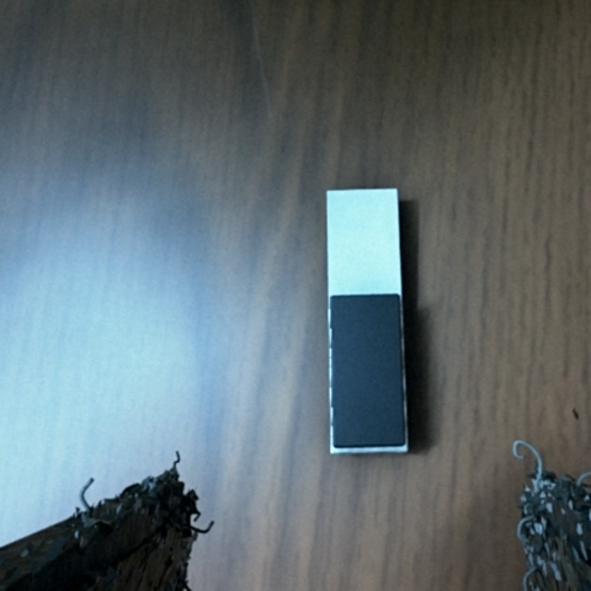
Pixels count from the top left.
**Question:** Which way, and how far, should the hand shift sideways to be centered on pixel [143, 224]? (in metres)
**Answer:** Left 0.055 m

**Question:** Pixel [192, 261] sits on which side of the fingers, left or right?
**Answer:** Left

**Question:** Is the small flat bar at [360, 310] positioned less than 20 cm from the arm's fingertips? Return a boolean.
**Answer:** True

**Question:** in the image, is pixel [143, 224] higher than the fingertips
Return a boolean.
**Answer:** True

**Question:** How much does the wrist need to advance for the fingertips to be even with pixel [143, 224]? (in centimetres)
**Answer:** 9.8 cm

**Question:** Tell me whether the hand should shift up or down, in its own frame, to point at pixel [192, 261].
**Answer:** Up

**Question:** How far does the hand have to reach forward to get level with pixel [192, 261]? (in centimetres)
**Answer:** 9.3 cm

